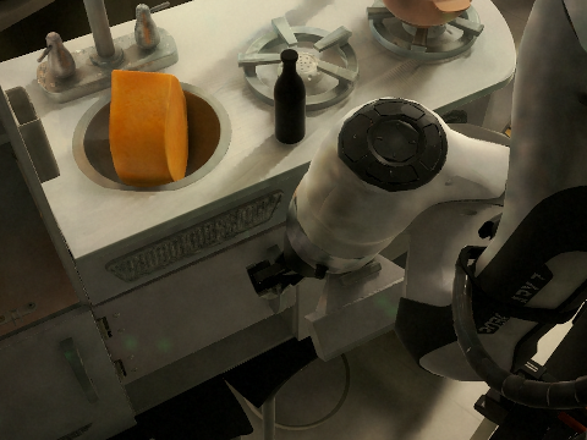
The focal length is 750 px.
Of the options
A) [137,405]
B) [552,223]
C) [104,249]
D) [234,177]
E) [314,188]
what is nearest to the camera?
[552,223]

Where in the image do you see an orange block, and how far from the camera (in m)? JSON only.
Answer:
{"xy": [149, 143], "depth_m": 0.730}

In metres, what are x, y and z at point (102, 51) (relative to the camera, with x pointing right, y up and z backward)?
(-0.209, 0.184, -0.823)

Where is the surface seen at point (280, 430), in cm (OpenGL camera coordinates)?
(-2.6, -42.4, -150.6)

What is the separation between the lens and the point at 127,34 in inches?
34.02

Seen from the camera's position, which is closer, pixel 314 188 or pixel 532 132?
pixel 532 132

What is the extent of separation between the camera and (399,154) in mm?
482

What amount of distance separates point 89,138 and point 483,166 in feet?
1.49

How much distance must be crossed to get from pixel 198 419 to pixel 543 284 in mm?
746

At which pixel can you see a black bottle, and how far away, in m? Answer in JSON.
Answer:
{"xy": [289, 80], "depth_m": 0.720}

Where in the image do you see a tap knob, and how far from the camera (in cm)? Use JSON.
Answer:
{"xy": [146, 23], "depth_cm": 82.4}

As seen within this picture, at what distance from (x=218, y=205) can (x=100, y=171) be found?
14.3 cm

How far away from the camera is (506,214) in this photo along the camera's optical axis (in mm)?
395

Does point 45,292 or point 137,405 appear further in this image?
point 137,405

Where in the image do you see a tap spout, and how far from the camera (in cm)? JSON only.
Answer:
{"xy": [103, 44], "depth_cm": 81.5}

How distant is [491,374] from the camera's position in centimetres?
34.5

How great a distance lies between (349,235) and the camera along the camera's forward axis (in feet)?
1.78

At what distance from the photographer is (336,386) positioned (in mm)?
1565

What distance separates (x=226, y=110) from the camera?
2.661ft

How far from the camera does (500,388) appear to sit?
0.34 metres

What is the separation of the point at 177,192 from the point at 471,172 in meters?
0.33
